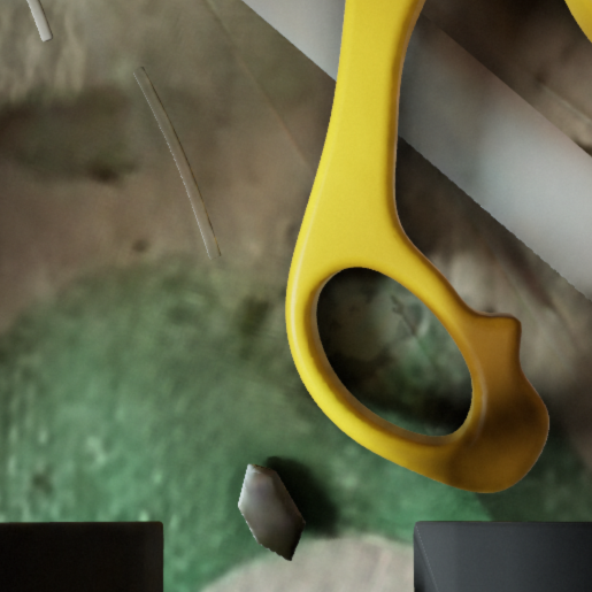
Query: Judge whether the spot at (x=571, y=281) lies more than 8.5 centimetres away from the camera. (yes/no)
Result: yes
Query: Judge whether the spot at (x=415, y=264) lies more than 14 centimetres away from the camera. (yes/no)
Result: no
Query: Judge whether the spot at (x=44, y=552) lies more than 1.6 centimetres away from the camera. (yes/no)
Result: yes
